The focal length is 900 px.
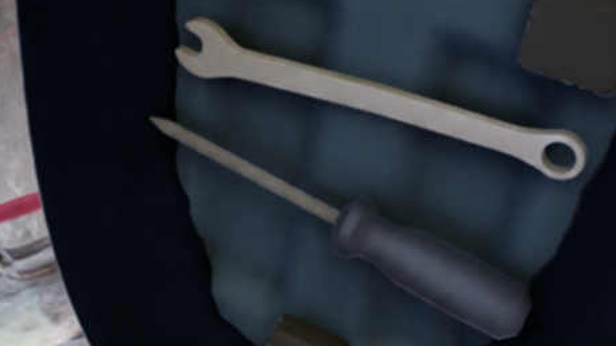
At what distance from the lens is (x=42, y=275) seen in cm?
133.6

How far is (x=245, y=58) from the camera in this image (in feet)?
1.015

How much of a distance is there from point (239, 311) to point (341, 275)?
0.184 feet

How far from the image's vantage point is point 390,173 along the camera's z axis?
31.0cm

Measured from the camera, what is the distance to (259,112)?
0.334 m

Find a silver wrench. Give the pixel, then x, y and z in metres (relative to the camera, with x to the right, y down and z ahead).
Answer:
[434, 117], at (0.041, -0.018, 0.287)

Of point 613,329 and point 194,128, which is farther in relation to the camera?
point 194,128

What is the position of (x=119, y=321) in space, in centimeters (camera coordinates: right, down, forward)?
(-7.6, 6.0, 37.0)

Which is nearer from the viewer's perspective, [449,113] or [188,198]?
[449,113]

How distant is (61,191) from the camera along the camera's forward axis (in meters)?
0.341

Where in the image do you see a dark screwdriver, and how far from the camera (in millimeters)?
(463, 290), 293 millimeters

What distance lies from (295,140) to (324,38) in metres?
0.044

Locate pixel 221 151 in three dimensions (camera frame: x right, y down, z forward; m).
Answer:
(-0.031, -0.008, 0.325)

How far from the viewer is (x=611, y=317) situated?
271mm

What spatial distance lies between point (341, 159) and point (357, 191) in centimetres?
1.3

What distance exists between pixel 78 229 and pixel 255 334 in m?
0.084

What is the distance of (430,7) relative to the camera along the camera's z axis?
274 millimetres

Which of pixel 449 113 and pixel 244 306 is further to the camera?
pixel 244 306

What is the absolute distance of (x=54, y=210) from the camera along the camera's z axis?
13.52 inches
